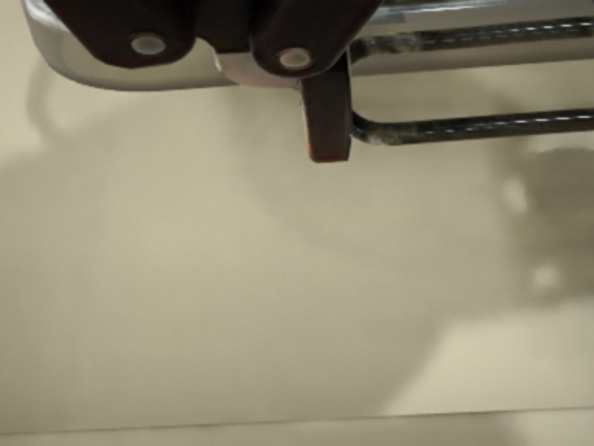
Is the surface at x=158, y=58 less than 10 inches away from where the picture was taken? Yes
Along the viewing direction, how far away is the surface at x=150, y=96? It's roughly 8.8 inches from the lens.
Camera-to-surface at x=102, y=250 range? 7.6 inches, roughly.
Find the distance between the surface at x=378, y=259 and the camera. It's roughly 7.3 inches from the lens.
I'd like the distance from the camera to the surface at x=359, y=264. Roughly 7.3 inches from the viewpoint.
How far are the surface at x=158, y=58 and the surface at x=150, y=96 from each other? Somewhere around 4.4 inches.
how far away is the surface at x=166, y=384 from the camera in this shot It's 6.8 inches away.
